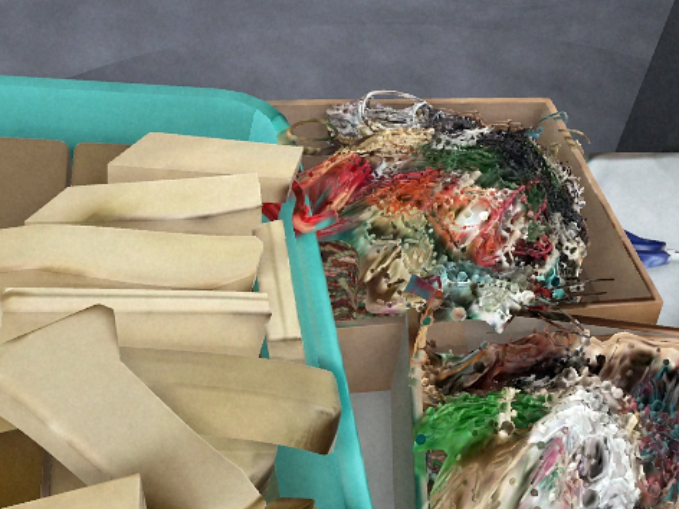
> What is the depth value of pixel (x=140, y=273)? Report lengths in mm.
419 millimetres.
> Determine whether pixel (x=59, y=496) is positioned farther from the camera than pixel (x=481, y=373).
No.
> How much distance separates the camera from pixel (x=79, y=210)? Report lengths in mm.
451 millimetres.
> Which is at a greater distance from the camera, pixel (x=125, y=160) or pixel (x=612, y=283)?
Pixel (x=612, y=283).
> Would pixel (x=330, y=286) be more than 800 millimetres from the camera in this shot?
No.
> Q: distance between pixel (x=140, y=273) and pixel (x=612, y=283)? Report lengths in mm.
315 millimetres.
